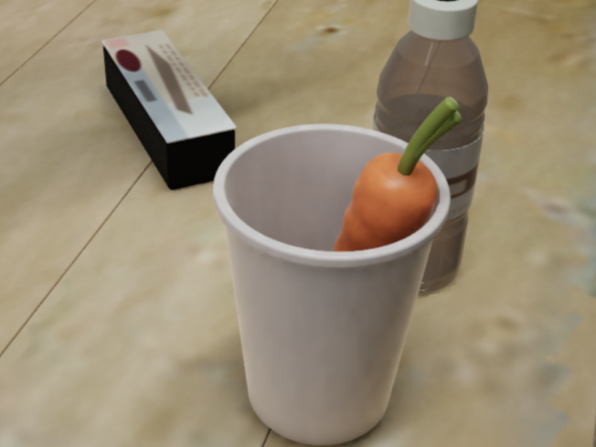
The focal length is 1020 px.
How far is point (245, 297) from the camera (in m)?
0.45
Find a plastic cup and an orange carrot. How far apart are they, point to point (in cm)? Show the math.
Plastic cup: pixel (304, 324), depth ≈ 43.6 cm
Orange carrot: pixel (381, 196), depth ≈ 42.4 cm
Offset in the image plane ≈ 6.3 cm
Depth offset = 43.6 − 42.4 = 1.2 cm
Straight-line distance = √(offset in the image plane² + depth offset²) = √(6.3² + 1.2²) = 6.4 cm
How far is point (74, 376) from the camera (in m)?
0.53
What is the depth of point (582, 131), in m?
0.73
